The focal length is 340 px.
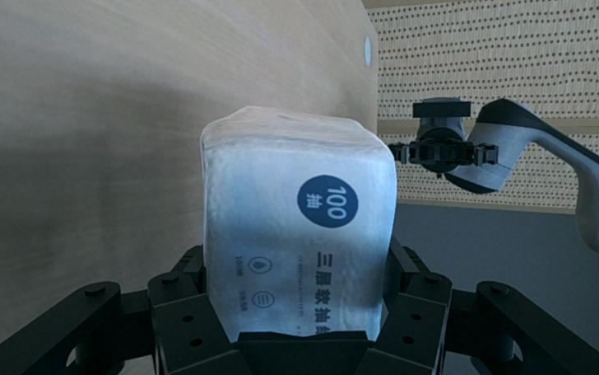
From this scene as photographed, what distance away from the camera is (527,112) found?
563 mm

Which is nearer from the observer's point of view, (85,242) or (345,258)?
(345,258)

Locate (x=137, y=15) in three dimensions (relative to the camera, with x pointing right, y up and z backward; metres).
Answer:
(-0.102, 0.110, -0.217)

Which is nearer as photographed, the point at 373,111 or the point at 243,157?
the point at 243,157

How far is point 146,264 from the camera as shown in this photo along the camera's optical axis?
0.796 ft

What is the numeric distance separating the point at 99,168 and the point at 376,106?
0.950m

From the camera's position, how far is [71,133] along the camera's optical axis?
187 mm

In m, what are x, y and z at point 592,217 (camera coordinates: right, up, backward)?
(0.482, -0.048, -0.539)

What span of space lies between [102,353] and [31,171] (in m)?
0.114

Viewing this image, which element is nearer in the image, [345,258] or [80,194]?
[345,258]

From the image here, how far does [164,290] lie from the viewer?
0.339 ft

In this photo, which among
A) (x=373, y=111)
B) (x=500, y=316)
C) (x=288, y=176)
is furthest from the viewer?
(x=373, y=111)

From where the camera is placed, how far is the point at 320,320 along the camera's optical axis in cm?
13.5

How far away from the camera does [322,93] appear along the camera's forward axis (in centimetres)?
56.1

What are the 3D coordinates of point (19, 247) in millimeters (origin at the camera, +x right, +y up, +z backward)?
(-129, -27, -171)

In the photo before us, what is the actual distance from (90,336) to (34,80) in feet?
0.439

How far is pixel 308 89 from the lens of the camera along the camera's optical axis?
50.1 centimetres

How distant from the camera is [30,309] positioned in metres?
0.179

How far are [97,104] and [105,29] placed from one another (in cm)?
4.4

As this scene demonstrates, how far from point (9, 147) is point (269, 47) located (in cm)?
27.6

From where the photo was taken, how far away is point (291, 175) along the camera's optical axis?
0.375ft

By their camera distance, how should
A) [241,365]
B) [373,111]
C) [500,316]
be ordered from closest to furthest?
1. [241,365]
2. [500,316]
3. [373,111]

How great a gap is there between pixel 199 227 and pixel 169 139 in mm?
78
